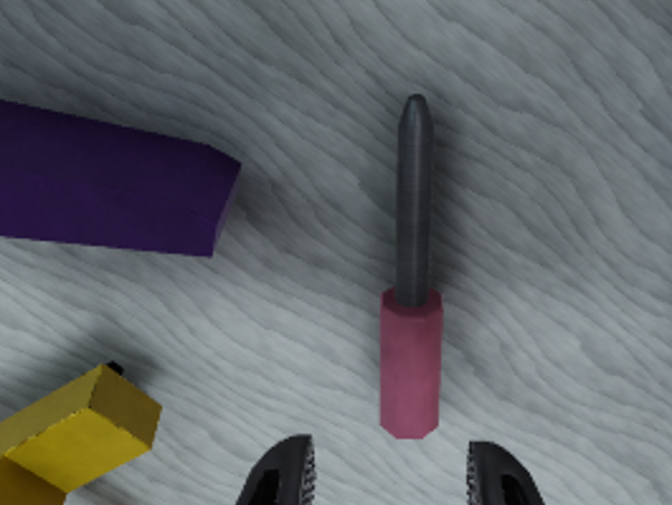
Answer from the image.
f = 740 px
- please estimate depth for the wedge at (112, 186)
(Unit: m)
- 0.129 meters
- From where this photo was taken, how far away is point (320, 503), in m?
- 0.207 meters
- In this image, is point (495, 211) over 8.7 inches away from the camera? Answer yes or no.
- no
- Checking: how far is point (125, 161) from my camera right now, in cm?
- 13.5 centimeters
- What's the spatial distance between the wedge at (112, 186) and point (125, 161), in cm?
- 0.8 centimeters
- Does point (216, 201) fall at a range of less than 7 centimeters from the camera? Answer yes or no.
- no
